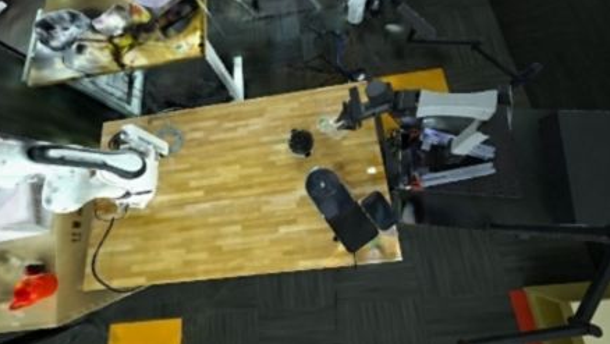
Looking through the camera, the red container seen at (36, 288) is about 882 mm away.
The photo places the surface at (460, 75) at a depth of 1879 mm.
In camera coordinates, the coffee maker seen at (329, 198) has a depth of 698 mm.
